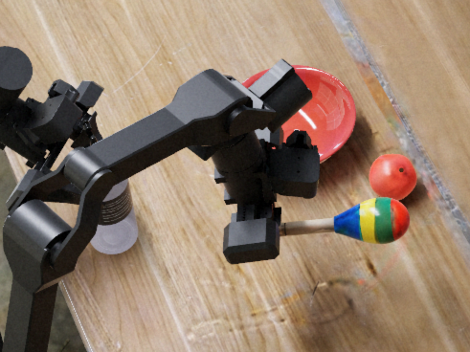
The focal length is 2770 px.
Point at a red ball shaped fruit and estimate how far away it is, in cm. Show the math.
Location: (387, 171)
Edges: (370, 171), (416, 181)
Size in pixels = √((416 - 370)² + (181 - 171)²) = 47 px
Actual size ≈ 5.7 cm
Distance = focal length × actual size / size in pixels = 2770 × 5.7 / 47 = 335.9 cm
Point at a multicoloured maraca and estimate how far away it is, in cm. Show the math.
Location: (375, 228)
Edges: (305, 220), (409, 220)
Size in pixels = 409 - 305 = 104 px
Actual size ≈ 12.3 cm
Distance = focal length × actual size / size in pixels = 2770 × 12.3 / 104 = 327.6 cm
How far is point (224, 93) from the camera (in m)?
3.014
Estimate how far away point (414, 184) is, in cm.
337.5
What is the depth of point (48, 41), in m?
3.601
